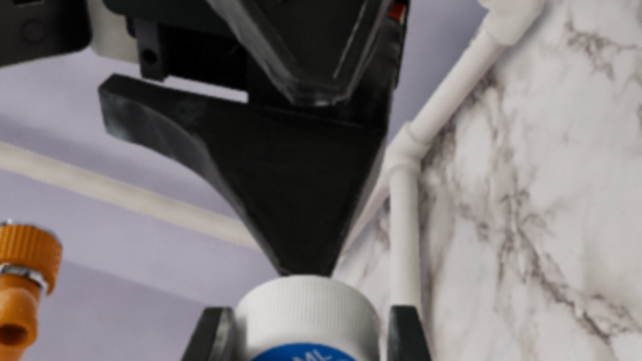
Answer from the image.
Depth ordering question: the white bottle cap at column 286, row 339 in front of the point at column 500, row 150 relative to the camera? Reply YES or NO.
YES
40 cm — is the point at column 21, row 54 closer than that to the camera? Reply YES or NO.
YES
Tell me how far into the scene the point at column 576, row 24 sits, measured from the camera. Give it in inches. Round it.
About 21 in
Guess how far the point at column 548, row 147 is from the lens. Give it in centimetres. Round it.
About 52 cm
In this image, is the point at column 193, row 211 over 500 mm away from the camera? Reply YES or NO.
YES
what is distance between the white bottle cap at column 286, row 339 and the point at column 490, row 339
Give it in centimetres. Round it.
About 39 cm
